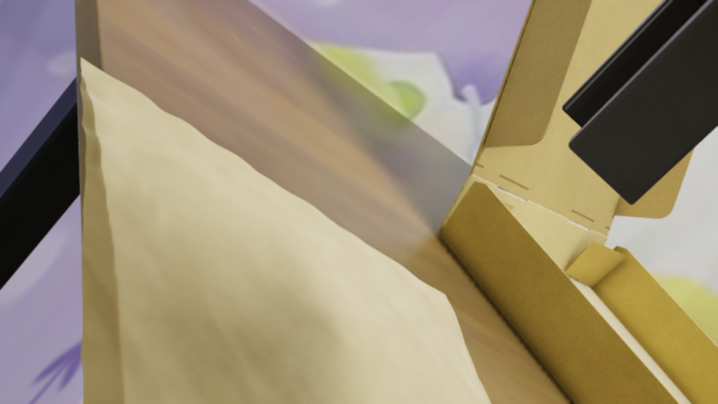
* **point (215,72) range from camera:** 0.527 metres
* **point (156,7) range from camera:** 0.540 metres
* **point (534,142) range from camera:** 0.569 metres
